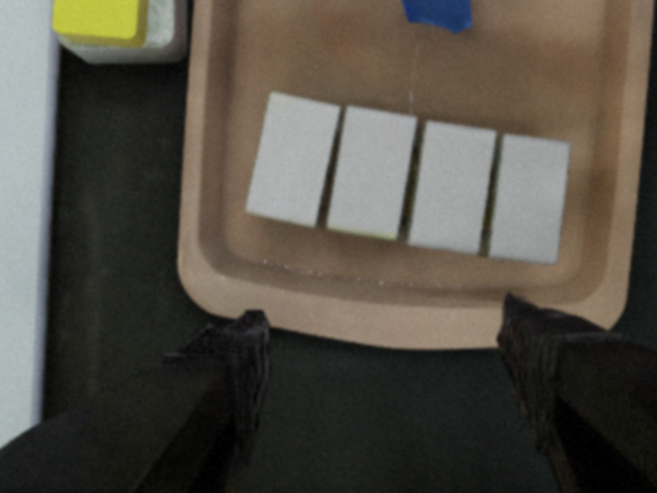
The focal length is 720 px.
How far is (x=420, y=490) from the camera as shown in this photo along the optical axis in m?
0.25

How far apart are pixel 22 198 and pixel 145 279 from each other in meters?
0.05

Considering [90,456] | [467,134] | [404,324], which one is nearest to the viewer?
[90,456]

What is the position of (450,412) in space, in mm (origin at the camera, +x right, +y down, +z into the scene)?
(42, 57, 249)

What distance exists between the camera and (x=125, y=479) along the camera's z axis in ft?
0.25

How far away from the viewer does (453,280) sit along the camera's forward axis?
24.6 centimetres

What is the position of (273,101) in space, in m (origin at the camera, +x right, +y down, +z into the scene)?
(-0.016, -0.042, 0.209)

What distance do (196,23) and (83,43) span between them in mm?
36

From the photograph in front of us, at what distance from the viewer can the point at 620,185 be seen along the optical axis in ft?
0.77

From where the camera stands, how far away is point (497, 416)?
249 millimetres

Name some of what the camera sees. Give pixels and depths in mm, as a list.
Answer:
- white sushi slice (384, 136): 208 mm

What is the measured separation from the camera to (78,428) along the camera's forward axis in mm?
91

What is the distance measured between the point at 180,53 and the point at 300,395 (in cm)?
12.3

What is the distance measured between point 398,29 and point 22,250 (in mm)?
147

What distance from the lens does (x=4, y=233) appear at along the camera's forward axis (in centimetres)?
24.3

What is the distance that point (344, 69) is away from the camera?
0.24 m

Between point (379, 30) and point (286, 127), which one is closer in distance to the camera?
point (286, 127)

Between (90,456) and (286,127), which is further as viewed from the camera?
(286,127)
